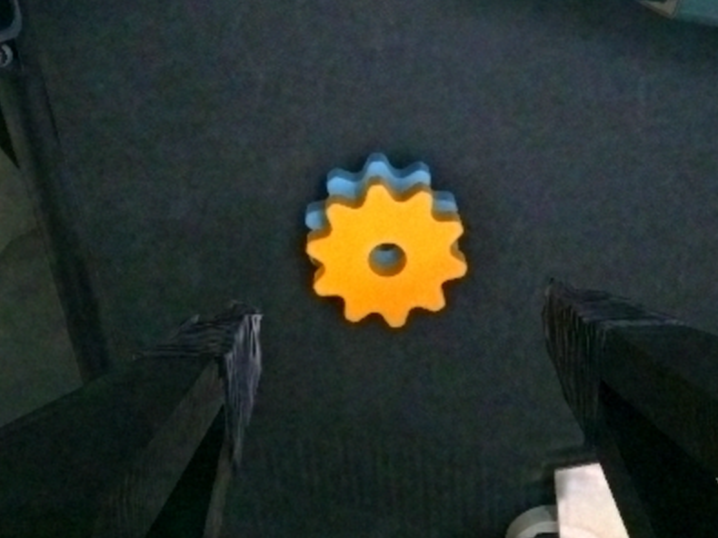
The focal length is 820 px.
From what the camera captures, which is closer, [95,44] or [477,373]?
[95,44]

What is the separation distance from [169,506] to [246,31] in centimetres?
17.3

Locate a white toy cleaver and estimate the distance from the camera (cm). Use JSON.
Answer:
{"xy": [593, 515], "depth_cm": 33.5}

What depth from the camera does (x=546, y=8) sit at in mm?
250

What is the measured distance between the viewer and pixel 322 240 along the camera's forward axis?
0.877ft

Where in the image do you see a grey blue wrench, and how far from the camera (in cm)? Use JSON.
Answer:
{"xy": [549, 517], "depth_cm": 34.1}

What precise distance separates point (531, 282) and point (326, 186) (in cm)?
8.3

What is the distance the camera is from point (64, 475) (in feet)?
0.267

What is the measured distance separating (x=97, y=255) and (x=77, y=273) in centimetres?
1.2

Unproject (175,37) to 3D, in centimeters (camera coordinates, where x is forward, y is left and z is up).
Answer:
(25.3, 5.7, 7.3)

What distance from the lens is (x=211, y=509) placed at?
11.9cm

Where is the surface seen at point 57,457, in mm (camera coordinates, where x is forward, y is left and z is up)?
(86, 31, -19)

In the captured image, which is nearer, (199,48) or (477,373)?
(199,48)

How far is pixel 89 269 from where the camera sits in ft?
0.963

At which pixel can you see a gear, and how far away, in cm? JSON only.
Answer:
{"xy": [349, 188], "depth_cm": 26.8}

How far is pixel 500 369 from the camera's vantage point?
31.5 centimetres

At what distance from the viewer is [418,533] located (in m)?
0.356

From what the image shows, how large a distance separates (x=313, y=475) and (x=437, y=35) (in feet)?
0.607

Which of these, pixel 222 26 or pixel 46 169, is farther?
pixel 46 169

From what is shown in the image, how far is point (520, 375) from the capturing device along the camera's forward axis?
317 millimetres
